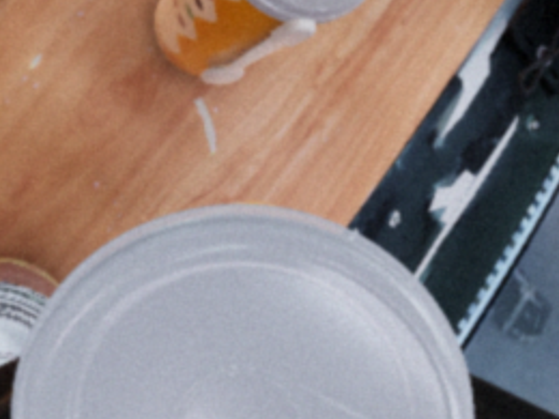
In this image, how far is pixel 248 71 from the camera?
379 mm

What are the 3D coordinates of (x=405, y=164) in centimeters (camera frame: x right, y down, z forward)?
(8.4, -3.1, 42.0)

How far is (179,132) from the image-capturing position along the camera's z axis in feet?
1.193

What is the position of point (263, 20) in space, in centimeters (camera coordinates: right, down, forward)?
(-0.6, -7.6, 24.8)

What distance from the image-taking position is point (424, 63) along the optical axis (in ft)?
1.403

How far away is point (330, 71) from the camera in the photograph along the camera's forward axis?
15.74 inches

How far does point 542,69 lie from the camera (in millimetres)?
441

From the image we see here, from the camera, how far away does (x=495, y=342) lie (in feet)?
1.496

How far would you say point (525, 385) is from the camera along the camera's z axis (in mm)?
471

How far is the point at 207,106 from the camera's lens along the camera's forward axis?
0.370 meters

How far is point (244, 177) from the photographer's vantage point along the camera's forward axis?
0.379m
